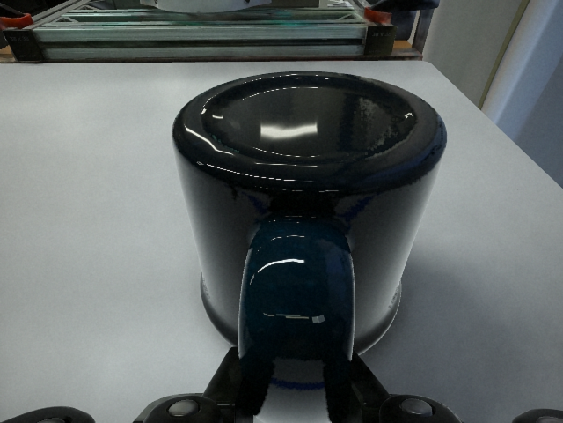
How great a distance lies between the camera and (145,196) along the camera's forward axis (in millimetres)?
224

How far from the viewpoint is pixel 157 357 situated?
5.64 inches

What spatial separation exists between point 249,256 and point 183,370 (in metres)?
0.096

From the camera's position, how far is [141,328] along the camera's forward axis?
0.153m

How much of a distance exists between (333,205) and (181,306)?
0.377 ft

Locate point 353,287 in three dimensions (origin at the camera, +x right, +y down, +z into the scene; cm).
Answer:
(1.5, 1.6, 6.8)

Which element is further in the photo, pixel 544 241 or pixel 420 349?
pixel 544 241

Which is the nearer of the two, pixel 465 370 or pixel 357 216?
pixel 357 216

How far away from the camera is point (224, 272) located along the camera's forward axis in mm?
112

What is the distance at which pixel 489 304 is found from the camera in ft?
0.532

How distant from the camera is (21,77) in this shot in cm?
38.8

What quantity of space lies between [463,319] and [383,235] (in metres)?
0.098

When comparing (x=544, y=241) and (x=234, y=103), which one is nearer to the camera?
(x=234, y=103)

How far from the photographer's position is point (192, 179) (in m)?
0.094

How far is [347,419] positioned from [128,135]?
0.950 ft

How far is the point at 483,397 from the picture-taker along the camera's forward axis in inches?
5.17

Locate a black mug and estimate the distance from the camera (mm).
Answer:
[315, 277], 66 mm

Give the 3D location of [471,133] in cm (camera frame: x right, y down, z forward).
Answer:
(17.3, -7.1, 28.9)
